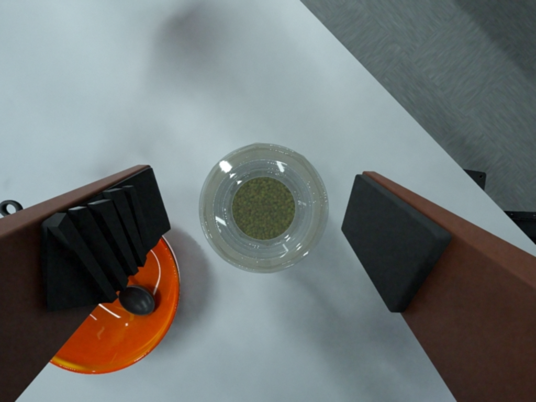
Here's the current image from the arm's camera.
Tell me how to nudge the arm so it's aiming right at the black scoop seen at (134, 296). Use centimetres. -> 19.0 centimeters to the left, 20.9 centimeters down
Lateral shift needed to align the end effector with the spot at pixel (224, 115)? Use centimetres. -> 6.6 centimeters to the left
In image space from the wrist cam, does the gripper go up or down toward the clear jar lid? -> down
